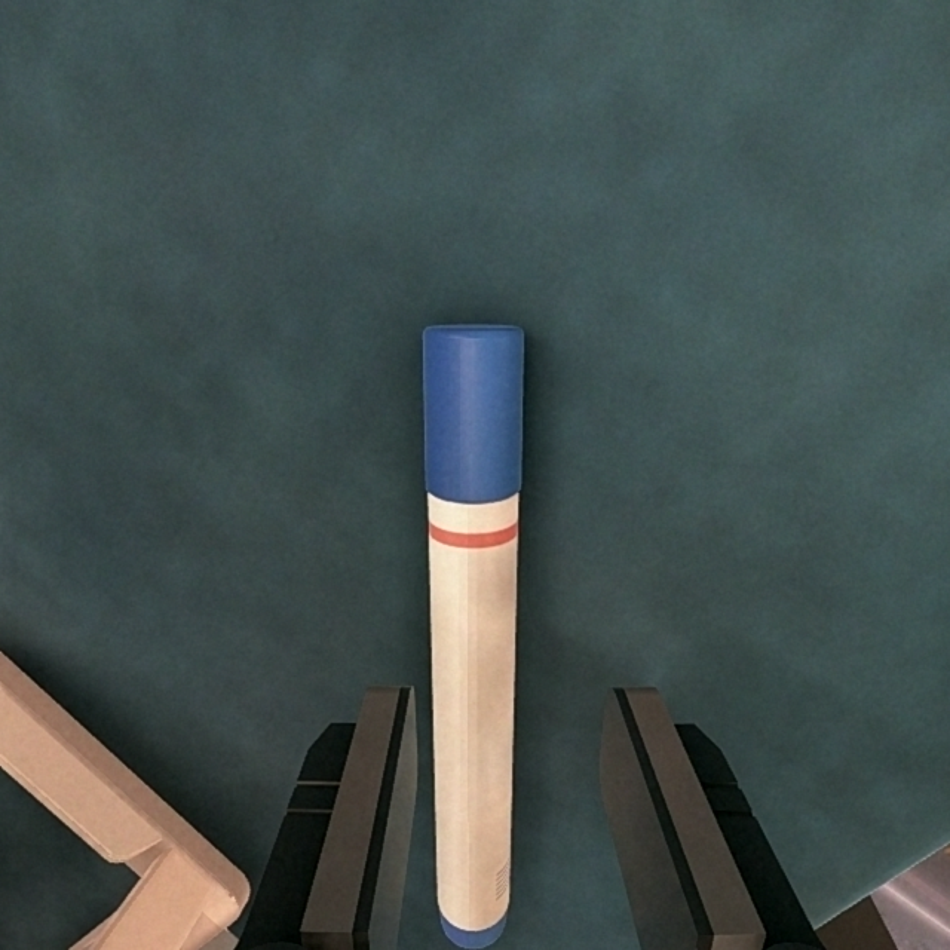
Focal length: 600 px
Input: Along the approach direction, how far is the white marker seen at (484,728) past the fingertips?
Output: Approximately 2.9 centimetres.
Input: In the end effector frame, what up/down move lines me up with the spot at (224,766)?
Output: Roughly 6.0 centimetres down.
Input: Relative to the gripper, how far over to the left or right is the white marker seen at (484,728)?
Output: Roughly 0.4 centimetres left.
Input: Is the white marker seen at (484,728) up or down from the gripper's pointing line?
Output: In the tool frame, pointing straight at the white marker seen at (484,728) requires the gripper to move down.
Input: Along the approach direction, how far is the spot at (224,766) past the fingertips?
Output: Something like 5.5 centimetres.
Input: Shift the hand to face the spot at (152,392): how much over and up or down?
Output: Approximately 7.8 centimetres left and 4.2 centimetres up.
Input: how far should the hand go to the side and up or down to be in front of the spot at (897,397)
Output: 7.4 centimetres right and 4.6 centimetres up to line up with the spot at (897,397).
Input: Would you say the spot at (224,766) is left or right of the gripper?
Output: Easy: left.
